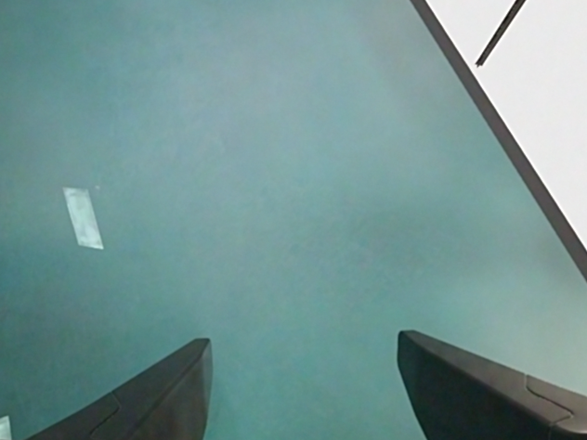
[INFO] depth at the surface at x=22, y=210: 22.4 cm
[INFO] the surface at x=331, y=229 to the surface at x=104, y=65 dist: 17.9 cm
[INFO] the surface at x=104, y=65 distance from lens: 25.9 cm
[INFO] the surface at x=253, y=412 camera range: 19.2 cm
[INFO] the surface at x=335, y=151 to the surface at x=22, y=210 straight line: 18.2 cm
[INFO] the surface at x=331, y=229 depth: 22.5 cm
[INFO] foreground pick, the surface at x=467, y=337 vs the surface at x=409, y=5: The surface at x=467, y=337
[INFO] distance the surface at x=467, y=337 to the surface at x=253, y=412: 11.4 cm
